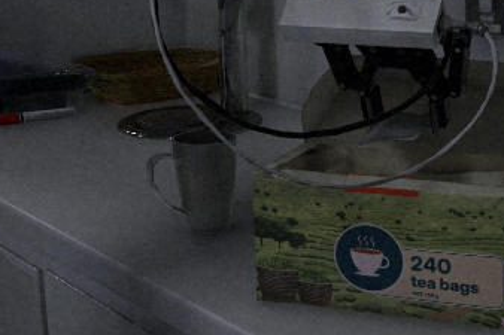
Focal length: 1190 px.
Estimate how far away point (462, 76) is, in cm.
104.8
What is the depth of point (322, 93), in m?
1.24
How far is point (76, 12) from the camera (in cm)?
202.5
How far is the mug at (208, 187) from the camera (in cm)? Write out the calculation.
Actual span: about 9.3 cm
Endpoints: (173, 152), (232, 211)
Span in the image = sqrt((232 - 173)^2 + (211 - 152)^2) = 83 px
Depth = focal length * actual span / span in the image = 1190 * 9.3 / 83 = 133.3 cm
